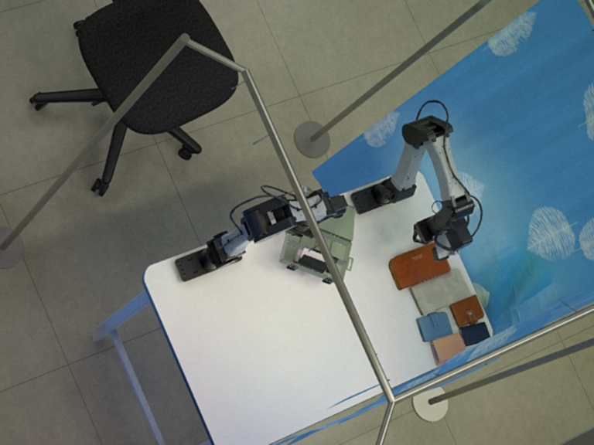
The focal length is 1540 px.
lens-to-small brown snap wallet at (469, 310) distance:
472 centimetres.
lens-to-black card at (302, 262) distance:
446 centimetres.
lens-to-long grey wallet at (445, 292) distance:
471 centimetres.
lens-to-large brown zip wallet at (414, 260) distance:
470 centimetres.
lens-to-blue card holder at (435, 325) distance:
467 centimetres.
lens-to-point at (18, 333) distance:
492 centimetres.
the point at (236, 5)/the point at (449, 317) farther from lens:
The point at (236, 5).
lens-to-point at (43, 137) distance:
514 centimetres.
